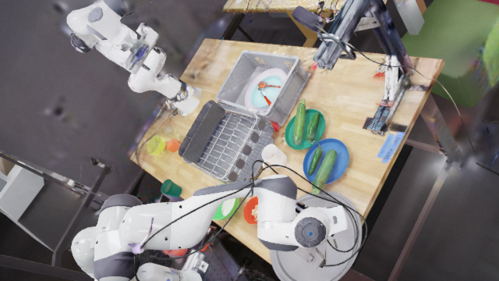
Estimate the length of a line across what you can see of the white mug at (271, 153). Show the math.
Real size ≈ 9.7 cm
Opposite edges: (262, 153), (286, 155)
Size in the image = √((286 - 262)² + (155 - 153)²) = 24 px
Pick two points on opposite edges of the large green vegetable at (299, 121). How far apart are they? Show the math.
Real size ≈ 19.7 cm
Opposite edges: (296, 145), (302, 99)
Size in the image = √((302 - 296)² + (145 - 99)²) = 46 px
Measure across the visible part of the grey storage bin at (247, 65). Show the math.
Real size ≈ 29.5 cm
Opposite edges: (249, 110), (281, 53)
Size in the image = √((281 - 249)² + (110 - 53)²) = 65 px
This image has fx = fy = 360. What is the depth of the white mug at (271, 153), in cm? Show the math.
Distance from the camera = focal length × real size / size in the image = 360 × 9.7 / 24 = 145.5 cm
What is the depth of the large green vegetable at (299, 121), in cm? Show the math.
Distance from the camera = focal length × real size / size in the image = 360 × 19.7 / 46 = 154.2 cm
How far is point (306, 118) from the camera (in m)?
1.52
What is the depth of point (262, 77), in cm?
177.8
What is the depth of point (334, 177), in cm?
130.4
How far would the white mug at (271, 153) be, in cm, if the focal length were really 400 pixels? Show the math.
Distance from the camera = focal length × real size / size in the image = 400 × 9.7 / 24 = 161.7 cm
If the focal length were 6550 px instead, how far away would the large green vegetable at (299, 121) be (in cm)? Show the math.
Distance from the camera = focal length × real size / size in the image = 6550 × 19.7 / 46 = 2805.1 cm
